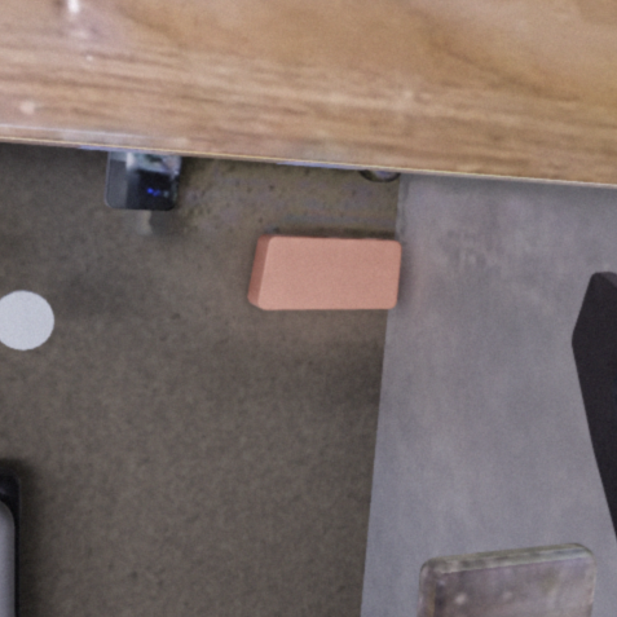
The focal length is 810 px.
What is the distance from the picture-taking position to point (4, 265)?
1052mm

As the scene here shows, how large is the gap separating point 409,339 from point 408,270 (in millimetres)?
101

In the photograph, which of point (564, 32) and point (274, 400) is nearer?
point (564, 32)

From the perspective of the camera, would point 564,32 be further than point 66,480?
No

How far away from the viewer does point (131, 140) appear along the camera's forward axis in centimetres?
24.5

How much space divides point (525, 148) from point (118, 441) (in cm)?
94.6

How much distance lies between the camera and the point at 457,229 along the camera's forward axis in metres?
1.060

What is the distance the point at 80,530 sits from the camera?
1.134 m

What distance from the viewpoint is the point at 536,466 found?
888mm

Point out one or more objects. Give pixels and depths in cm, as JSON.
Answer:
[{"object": "salmon-pink rectangular block", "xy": [346, 274], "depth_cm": 114.7}]

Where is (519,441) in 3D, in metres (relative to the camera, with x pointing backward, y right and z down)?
(-0.918, 0.240, 0.152)

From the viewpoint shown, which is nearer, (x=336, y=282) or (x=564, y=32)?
(x=564, y=32)

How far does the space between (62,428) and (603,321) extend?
1077 mm

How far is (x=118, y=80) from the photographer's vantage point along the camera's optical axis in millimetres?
241

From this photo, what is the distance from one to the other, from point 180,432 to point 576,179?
937 millimetres

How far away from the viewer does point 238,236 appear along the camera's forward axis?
1.149 m

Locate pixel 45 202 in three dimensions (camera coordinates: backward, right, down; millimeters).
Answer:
(-1058, -345, -139)

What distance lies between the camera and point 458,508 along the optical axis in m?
1.035
